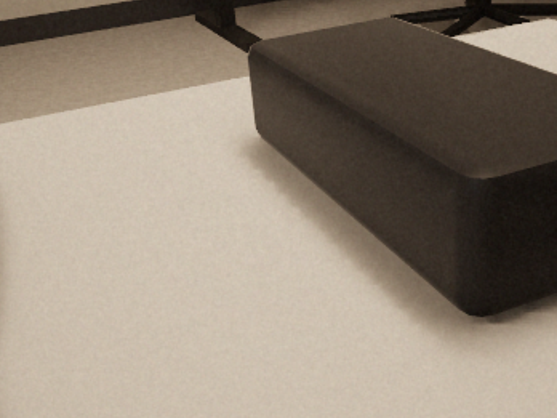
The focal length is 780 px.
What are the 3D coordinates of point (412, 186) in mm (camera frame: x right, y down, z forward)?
(28, -5, 163)

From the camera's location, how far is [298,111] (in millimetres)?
216

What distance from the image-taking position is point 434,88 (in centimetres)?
18.8

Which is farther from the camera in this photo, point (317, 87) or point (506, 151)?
point (317, 87)

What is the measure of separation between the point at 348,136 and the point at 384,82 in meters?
0.020

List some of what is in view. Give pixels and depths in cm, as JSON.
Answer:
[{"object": "power supply box", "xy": [394, 111], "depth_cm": 17.7}]

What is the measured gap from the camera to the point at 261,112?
24.8cm

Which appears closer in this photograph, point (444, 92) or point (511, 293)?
point (511, 293)

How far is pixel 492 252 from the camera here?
5.88 inches

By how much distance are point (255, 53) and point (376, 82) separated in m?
0.058

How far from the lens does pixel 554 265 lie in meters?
0.157

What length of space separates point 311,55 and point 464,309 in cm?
9.9

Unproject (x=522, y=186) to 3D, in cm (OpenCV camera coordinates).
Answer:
(4.6, -0.4, 14.6)

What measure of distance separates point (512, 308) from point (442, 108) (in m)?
0.048

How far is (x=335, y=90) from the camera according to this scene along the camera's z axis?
0.645ft

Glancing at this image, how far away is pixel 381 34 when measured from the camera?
0.241 meters

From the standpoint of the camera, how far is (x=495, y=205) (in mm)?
145
